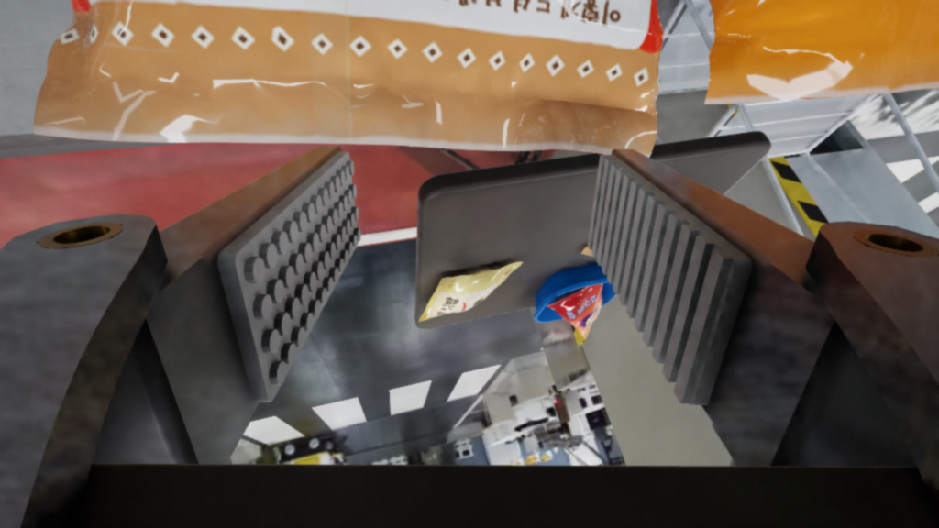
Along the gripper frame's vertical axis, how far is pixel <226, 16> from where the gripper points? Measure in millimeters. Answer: up 38 millimeters
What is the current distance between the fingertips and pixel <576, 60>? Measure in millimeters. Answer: around 57 millimeters
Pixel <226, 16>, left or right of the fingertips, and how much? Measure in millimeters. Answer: left 58 millimeters
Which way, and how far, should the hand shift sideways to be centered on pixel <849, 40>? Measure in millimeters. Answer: right 121 millimeters
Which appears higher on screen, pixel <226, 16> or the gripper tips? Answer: pixel <226, 16>
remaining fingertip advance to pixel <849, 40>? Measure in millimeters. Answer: around 60 millimeters
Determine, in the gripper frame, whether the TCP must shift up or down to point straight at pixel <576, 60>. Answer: up
